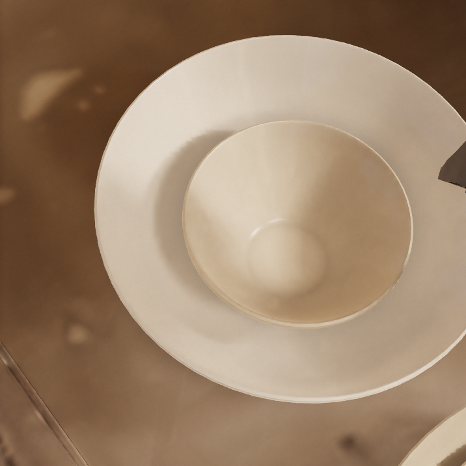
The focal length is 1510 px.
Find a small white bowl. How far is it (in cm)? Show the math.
Position in the image: (293, 258)
Edge pixels: (182, 224), (412, 224)
Size in the image = 412 - 182 = 230 px
Real size: about 10.0 cm
Distance from the camera = focal length * real size / size in the image = 1510 * 10.0 / 230 = 65.7 cm
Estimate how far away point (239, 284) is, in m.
0.665
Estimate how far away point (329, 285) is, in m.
0.677
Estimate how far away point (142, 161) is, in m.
0.659
